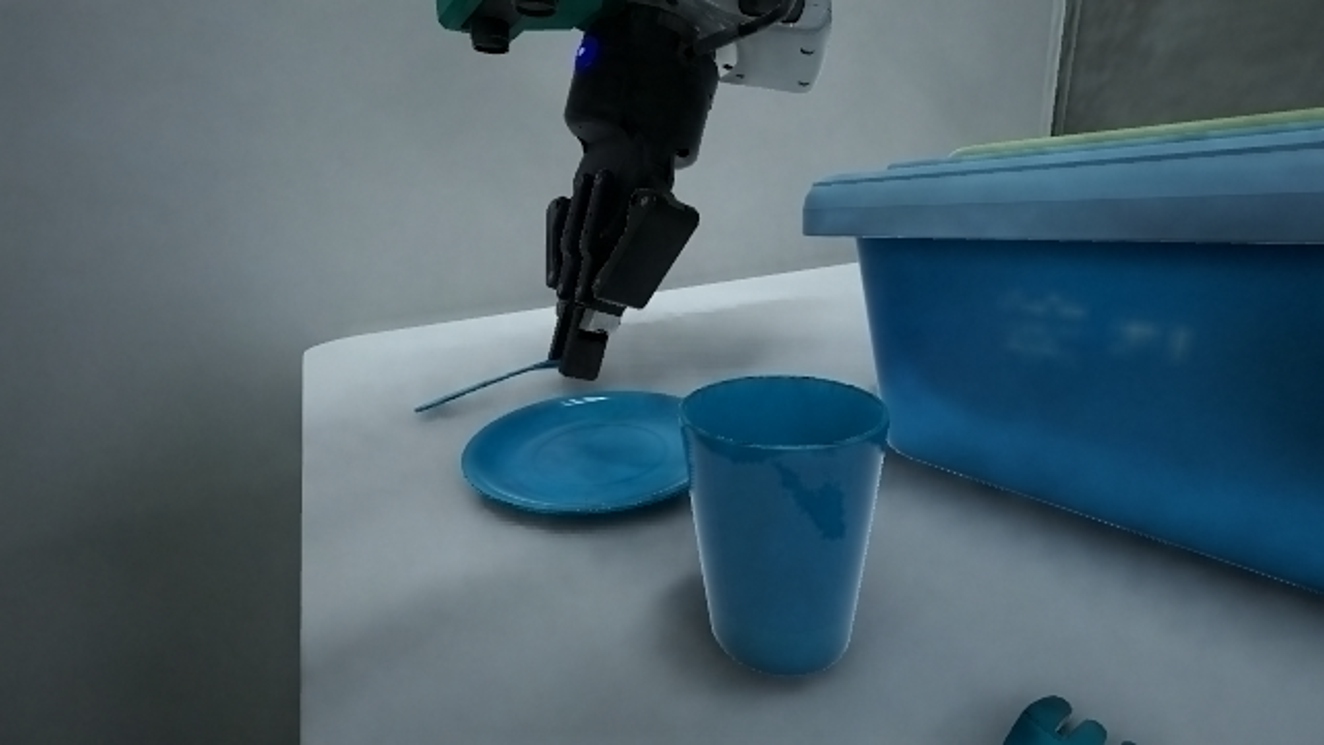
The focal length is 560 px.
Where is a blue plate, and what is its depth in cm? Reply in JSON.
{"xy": [557, 464], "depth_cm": 20.6}
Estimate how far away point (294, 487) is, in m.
0.492
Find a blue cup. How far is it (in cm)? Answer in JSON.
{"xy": [758, 501], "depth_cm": 9.8}
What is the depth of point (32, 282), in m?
0.380
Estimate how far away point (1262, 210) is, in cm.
10.5
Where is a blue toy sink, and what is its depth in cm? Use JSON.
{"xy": [1118, 183], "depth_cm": 12.2}
